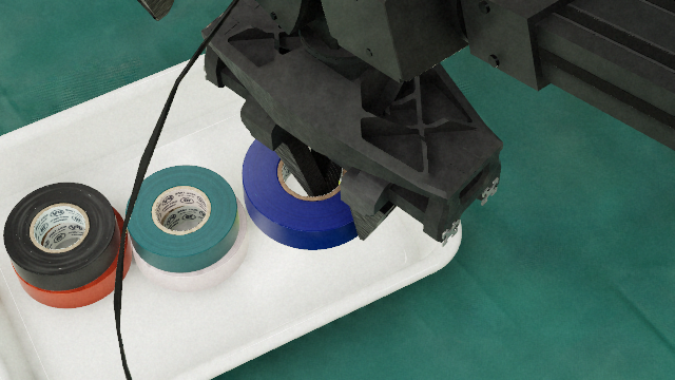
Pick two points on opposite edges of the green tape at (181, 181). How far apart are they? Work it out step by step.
True size ≈ 7.2 cm
Opposite edges: (168, 272), (204, 167)
Size in the image = √((204 - 168)² + (272 - 167)²) = 111 px
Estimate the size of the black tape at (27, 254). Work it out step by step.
True size ≈ 6.9 cm
Opposite edges: (9, 257), (114, 215)
Size in the image = √((114 - 9)² + (257 - 215)²) = 113 px
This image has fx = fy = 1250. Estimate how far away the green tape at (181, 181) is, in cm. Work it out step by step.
Depth = focal length · true size / size in the image = 1250 · 7.2 / 111 = 81.1 cm
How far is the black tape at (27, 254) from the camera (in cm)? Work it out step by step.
Depth = focal length · true size / size in the image = 1250 · 6.9 / 113 = 76.3 cm
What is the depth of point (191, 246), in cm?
76.7
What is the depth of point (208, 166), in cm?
85.0
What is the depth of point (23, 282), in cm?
78.0
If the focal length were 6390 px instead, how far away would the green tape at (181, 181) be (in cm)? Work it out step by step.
Depth = focal length · true size / size in the image = 6390 · 7.2 / 111 = 414.5 cm
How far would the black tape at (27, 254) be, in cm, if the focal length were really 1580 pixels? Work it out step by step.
Depth = focal length · true size / size in the image = 1580 · 6.9 / 113 = 96.5 cm
